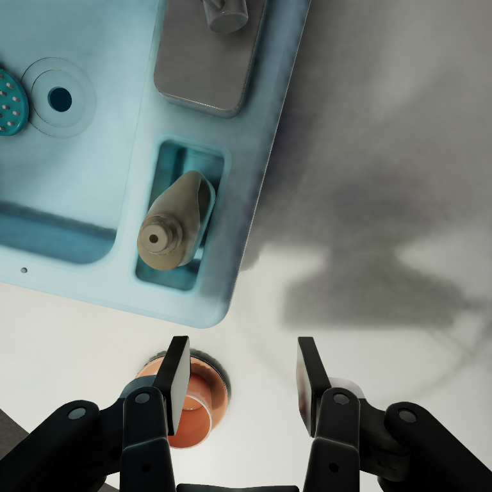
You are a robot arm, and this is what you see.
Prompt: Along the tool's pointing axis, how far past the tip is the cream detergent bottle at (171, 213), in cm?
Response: About 2.2 cm.

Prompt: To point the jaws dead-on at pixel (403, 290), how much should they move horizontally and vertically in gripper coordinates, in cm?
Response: Right 15.7 cm and down 3.2 cm.

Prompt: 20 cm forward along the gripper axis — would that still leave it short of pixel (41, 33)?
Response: No.

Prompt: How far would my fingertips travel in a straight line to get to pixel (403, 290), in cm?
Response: About 22.1 cm.

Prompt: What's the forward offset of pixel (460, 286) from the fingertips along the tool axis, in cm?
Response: About 15.1 cm.

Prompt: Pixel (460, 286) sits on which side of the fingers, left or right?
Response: Right.

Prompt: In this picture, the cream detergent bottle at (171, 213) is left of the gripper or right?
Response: Left.

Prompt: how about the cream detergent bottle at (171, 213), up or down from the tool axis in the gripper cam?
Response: Up.

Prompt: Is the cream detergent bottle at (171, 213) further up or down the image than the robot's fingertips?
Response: Up.

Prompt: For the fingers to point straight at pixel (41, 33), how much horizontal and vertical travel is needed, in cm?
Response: Left 14.8 cm and up 18.1 cm.

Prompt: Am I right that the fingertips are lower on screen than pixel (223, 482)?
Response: No.

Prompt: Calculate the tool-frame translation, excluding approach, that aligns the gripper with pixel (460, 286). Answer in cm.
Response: Right 21.2 cm and down 2.8 cm.

